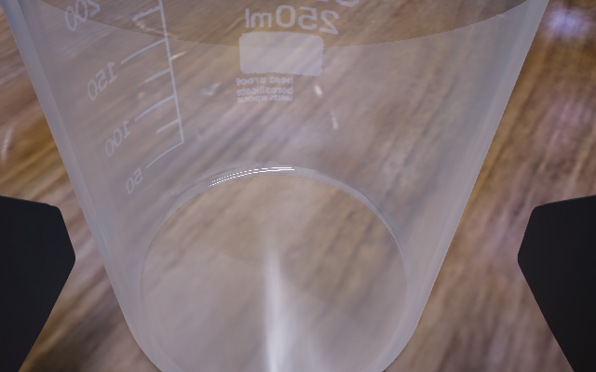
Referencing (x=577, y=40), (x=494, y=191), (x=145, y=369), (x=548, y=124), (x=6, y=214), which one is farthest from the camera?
(x=577, y=40)

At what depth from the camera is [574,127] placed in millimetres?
168

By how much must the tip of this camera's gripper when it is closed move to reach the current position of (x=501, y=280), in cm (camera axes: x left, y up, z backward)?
(-4.9, -1.5, -4.1)

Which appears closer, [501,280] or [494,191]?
[501,280]

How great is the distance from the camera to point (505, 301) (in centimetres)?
12.3

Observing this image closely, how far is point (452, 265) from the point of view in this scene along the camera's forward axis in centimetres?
12.9

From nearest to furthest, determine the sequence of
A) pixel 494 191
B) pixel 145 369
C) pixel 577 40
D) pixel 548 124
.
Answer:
pixel 145 369, pixel 494 191, pixel 548 124, pixel 577 40

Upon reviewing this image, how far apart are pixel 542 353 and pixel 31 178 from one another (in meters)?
0.14

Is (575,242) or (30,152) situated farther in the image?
(30,152)

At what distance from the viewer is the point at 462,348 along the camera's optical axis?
0.375 feet

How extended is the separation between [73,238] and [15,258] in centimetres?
6.4

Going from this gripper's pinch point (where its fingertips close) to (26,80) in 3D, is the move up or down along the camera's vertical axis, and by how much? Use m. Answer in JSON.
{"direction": "up", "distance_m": 0.042}

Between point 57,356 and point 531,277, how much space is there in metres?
0.09

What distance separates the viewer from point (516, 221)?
0.14 metres

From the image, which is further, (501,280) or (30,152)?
(30,152)

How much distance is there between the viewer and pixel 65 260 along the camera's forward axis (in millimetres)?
85

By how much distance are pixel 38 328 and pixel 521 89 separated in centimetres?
16.4

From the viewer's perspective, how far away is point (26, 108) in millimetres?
165

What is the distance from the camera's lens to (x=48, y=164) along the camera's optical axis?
0.15 m

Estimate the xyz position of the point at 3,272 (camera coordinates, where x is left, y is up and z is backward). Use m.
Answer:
(0.038, -0.011, -0.067)

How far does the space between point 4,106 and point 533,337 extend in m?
0.16

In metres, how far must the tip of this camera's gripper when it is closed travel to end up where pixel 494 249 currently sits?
0.07

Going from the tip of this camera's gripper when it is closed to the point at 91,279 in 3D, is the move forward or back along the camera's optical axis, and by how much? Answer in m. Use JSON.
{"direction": "forward", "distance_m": 0.037}

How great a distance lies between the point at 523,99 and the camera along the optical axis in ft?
0.58

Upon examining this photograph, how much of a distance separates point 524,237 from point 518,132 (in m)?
0.09

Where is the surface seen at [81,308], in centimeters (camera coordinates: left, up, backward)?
(4.8, -2.7, -11.8)

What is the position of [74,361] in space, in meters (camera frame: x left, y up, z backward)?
(0.046, -0.036, -0.109)
